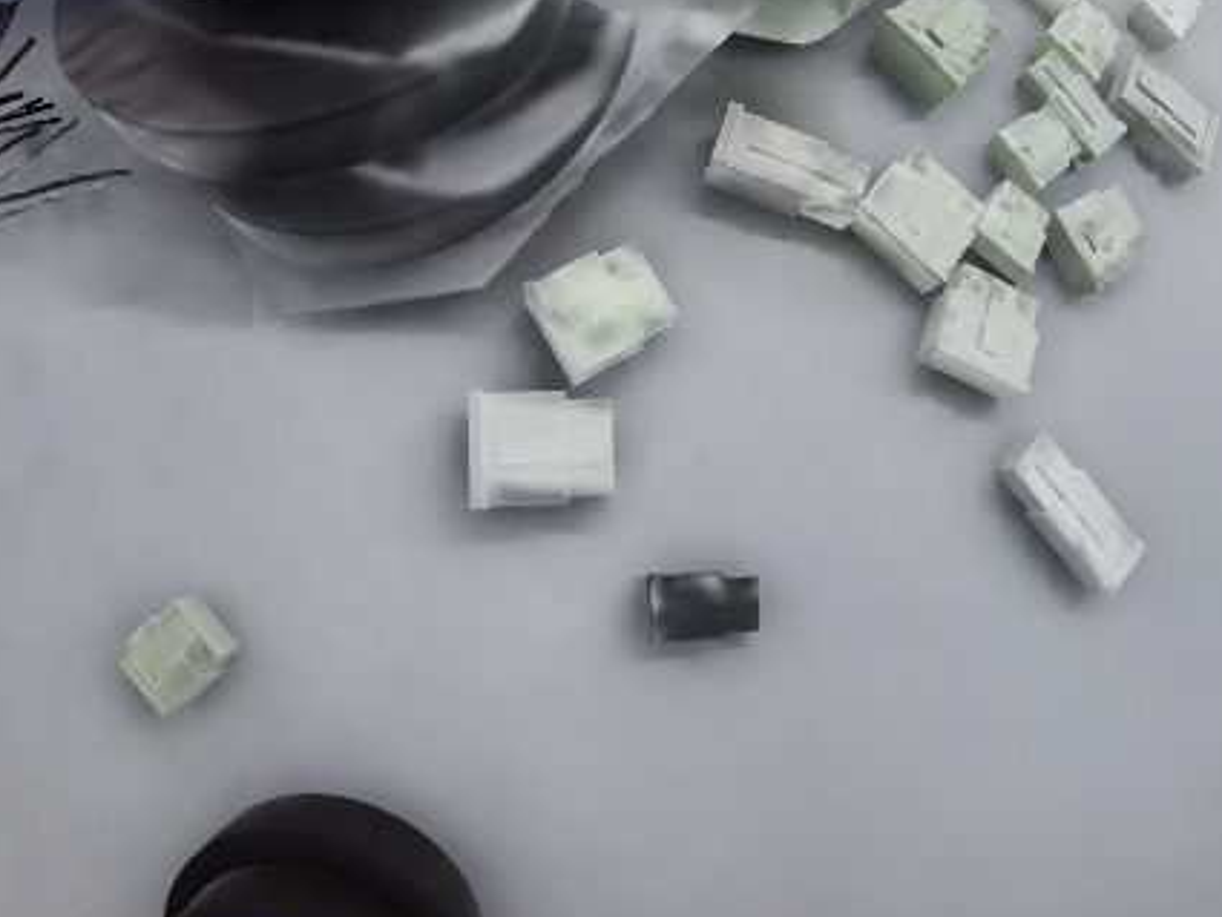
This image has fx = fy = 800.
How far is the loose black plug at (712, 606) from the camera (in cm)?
13.7
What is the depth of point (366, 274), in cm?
13.6
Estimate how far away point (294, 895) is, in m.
0.111
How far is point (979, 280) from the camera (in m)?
0.135
